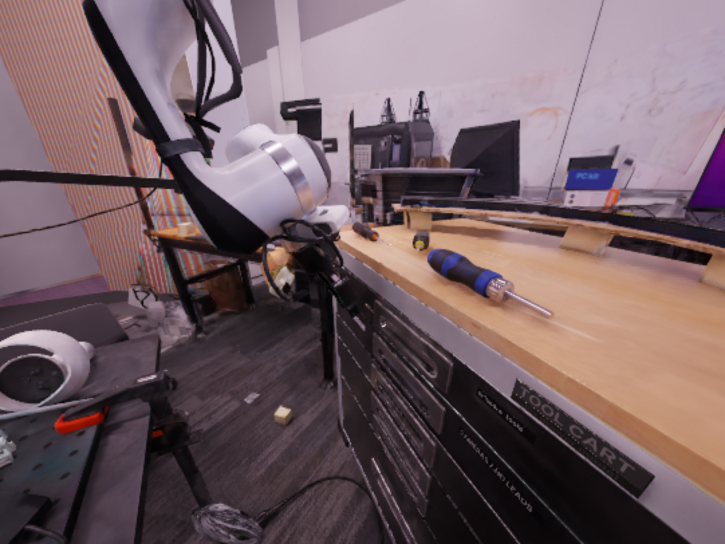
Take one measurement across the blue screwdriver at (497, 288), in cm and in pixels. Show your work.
Physical span ≈ 17.2 cm
Opposite edges: (428, 254), (553, 316)
Span in pixels = √((553 − 428)² + (316 − 254)²) = 140 px
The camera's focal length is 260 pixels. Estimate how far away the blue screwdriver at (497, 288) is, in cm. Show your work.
Distance = focal length × physical span / span in pixels = 260 × 17.2 / 140 = 31.9 cm
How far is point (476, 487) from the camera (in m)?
0.321
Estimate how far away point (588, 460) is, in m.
0.194
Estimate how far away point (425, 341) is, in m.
0.361
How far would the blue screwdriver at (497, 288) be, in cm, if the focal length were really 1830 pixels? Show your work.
Distance = focal length × physical span / span in pixels = 1830 × 17.2 / 140 = 224.8 cm
